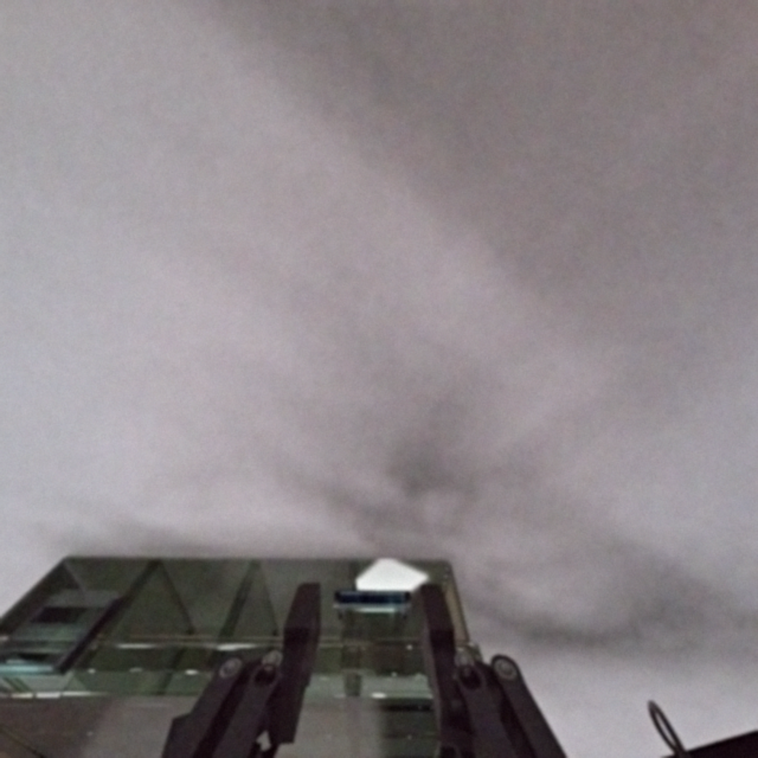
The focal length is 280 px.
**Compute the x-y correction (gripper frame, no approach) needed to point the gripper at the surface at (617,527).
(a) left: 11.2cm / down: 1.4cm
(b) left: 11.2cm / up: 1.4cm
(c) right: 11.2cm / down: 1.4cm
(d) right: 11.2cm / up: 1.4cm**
d

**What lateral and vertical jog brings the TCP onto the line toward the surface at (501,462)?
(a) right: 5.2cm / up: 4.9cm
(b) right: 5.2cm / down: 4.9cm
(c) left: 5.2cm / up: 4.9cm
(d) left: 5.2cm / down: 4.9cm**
a

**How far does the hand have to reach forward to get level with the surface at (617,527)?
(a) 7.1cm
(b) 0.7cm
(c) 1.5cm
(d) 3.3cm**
d

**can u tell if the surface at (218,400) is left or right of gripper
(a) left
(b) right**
a

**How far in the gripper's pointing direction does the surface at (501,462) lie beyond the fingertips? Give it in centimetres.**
1.8cm

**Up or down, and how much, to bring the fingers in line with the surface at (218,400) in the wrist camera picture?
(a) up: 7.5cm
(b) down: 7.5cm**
a

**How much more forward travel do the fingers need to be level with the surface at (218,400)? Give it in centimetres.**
0.8cm

